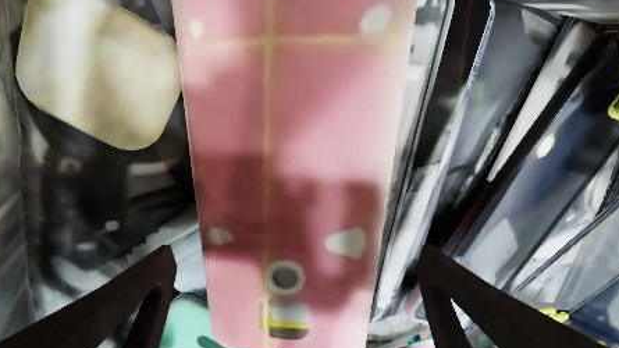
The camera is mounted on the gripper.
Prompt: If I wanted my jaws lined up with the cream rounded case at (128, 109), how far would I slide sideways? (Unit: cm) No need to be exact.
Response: 6 cm left

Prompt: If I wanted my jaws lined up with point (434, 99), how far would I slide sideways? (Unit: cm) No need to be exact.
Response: 6 cm right

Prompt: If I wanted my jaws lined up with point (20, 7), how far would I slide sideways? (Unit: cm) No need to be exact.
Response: 9 cm left

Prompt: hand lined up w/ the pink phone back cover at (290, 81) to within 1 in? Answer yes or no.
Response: No

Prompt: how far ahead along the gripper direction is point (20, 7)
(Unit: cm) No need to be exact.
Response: About 3 cm

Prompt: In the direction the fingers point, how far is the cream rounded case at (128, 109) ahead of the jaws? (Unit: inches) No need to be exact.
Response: About 1 in

